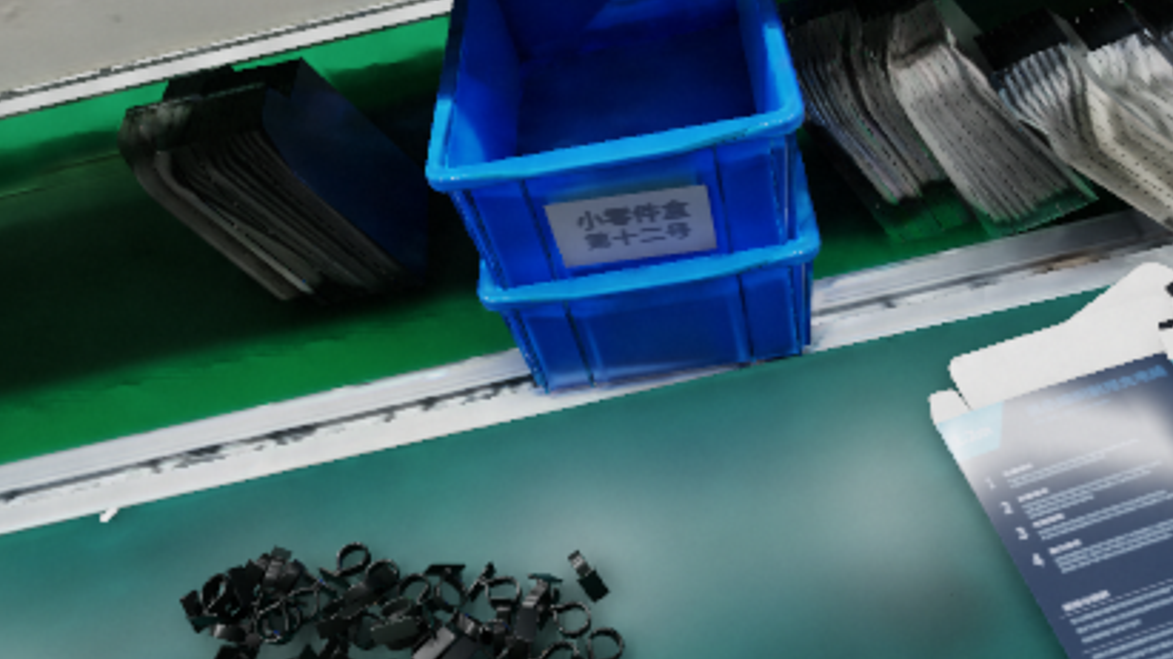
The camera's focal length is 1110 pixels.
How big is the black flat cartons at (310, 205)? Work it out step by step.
Actual size ≈ 15.4 cm
Endpoints: (174, 78), (401, 290)
Size in the image = √((401 - 174)² + (290 - 78)²) = 311 px
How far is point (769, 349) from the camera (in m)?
0.462
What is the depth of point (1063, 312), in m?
0.454
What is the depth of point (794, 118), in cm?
37.2
